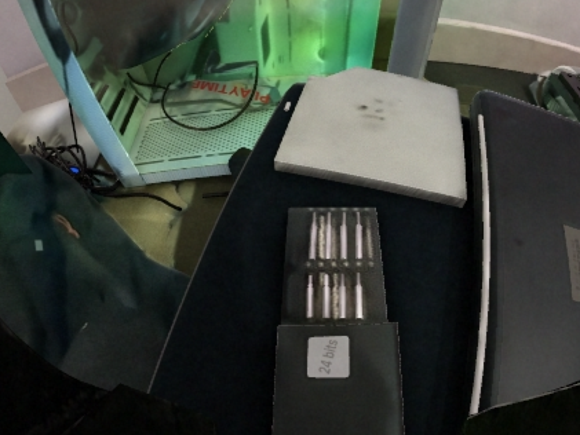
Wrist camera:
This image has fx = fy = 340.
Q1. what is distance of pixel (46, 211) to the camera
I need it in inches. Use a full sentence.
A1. Pixel (46, 211) is at a depth of 13.2 in.

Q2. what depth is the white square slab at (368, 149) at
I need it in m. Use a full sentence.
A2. The range from the camera to the white square slab at (368, 149) is 0.212 m.

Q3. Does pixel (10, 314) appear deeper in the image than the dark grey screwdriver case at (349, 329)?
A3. yep

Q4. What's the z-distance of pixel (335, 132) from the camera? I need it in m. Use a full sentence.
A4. Pixel (335, 132) sits 0.222 m from the camera.

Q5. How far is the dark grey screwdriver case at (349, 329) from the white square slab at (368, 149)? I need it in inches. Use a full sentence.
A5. Measured in 3D, the distance from the dark grey screwdriver case at (349, 329) to the white square slab at (368, 149) is 4.7 in.

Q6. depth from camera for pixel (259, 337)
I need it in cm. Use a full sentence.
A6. The distance between the lens and pixel (259, 337) is 16.0 cm.

